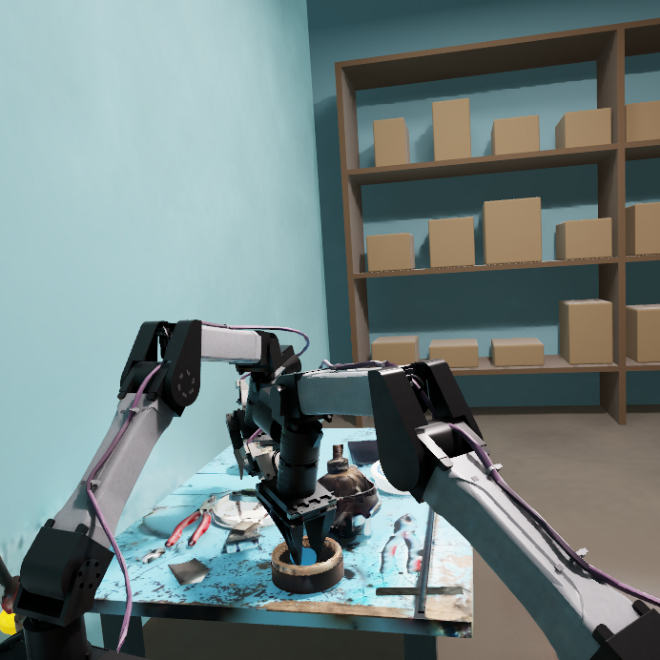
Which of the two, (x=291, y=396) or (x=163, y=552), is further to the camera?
(x=163, y=552)

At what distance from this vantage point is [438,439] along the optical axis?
0.58 meters

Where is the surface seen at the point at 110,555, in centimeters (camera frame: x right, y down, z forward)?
(-26.3, 27.1, 70.8)

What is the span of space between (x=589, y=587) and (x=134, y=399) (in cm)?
58.7

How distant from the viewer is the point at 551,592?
18.42 inches

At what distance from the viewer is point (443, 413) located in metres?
0.64

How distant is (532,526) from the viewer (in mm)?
511

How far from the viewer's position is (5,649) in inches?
27.88

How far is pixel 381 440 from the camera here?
605mm

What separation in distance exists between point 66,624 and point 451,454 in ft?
1.49

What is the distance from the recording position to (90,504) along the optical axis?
0.70m

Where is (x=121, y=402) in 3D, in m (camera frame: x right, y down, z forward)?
(-0.281, 0.098, 0.804)

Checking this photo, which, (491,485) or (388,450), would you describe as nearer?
(491,485)

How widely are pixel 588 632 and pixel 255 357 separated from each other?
67.7 cm

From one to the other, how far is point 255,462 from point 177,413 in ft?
0.54

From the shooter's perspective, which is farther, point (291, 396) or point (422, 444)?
point (291, 396)

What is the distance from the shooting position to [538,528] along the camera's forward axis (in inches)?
20.09
